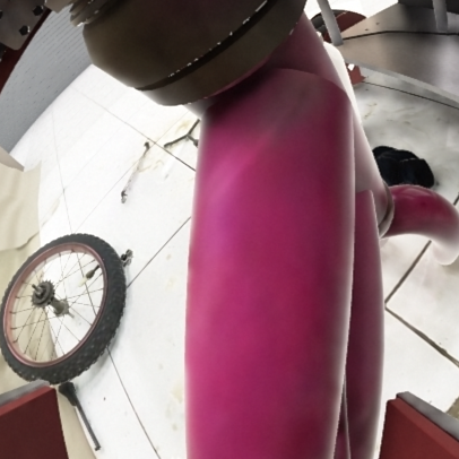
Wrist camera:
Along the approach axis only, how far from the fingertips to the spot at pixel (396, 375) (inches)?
about 10.5 in

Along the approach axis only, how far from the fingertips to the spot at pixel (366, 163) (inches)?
about 1.1 in

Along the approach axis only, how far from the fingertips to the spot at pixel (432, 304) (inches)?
about 10.9 in

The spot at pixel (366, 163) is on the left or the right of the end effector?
right

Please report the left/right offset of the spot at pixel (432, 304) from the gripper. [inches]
right by 9.5 in

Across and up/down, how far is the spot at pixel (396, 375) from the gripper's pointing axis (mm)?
right by 185 mm and down by 83 mm

